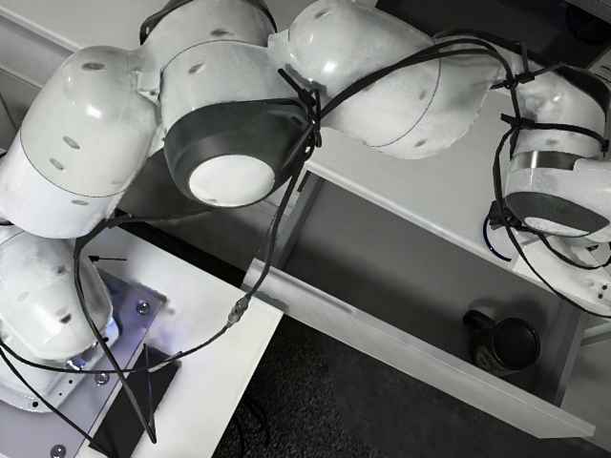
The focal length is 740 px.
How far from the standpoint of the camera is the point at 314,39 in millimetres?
579

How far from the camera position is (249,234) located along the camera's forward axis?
1574 mm

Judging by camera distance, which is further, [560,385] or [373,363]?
[373,363]

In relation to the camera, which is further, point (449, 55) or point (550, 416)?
point (550, 416)

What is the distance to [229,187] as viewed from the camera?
57.1 centimetres

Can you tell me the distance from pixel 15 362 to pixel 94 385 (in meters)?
0.13

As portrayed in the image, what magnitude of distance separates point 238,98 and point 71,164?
0.527 ft

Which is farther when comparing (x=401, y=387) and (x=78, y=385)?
(x=401, y=387)

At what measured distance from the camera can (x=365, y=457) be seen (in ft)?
6.20

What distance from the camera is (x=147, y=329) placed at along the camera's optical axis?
1.14 metres

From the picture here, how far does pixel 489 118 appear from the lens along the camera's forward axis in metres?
1.20

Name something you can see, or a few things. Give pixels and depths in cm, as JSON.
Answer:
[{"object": "black mug", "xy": [500, 349], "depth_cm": 121.0}]

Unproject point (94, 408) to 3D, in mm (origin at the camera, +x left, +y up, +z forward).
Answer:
(311, -266, 1088)

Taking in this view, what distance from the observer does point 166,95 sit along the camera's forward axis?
0.59 m

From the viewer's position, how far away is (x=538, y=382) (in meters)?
1.28

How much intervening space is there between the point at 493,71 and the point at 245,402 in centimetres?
112.7

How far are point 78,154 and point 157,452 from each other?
2.082 feet

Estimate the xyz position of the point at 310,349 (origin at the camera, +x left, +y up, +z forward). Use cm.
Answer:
(-1.4, -31.9, 194.6)
